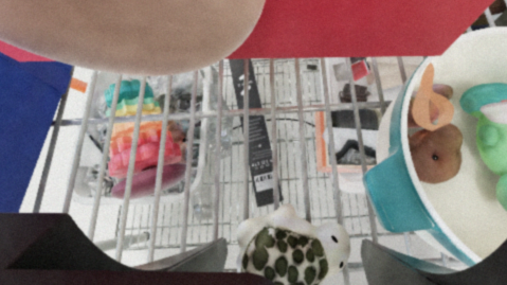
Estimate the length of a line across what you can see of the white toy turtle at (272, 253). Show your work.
Real size ≈ 5.4 cm
Opposite edges: (236, 231), (322, 283)
Apparent size = √((322 − 236)² + (283 − 231)²) = 100 px
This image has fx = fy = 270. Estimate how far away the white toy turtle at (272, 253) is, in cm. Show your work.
Distance = focal length × real size / apparent size = 270 × 5.4 / 100 = 14.6 cm
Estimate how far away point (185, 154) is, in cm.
67.1
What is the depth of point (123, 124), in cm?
56.6
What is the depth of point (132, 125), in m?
0.56
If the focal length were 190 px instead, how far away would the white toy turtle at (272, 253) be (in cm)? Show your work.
Distance = focal length × real size / apparent size = 190 × 5.4 / 100 = 10.3 cm
